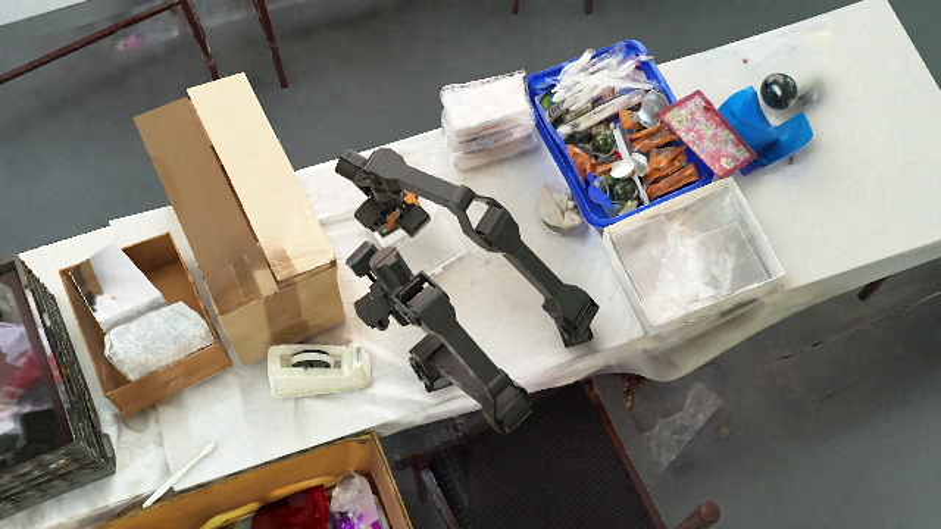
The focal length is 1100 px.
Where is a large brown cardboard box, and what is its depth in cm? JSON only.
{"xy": [256, 265], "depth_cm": 207.8}
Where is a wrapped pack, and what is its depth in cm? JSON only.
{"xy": [478, 116], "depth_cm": 238.7}
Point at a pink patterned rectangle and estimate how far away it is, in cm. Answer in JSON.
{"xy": [716, 143], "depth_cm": 245.1}
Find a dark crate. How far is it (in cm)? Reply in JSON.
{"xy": [71, 457], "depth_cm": 209.9}
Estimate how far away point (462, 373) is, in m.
2.11
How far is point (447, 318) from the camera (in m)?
1.95
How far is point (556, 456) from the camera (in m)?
2.56
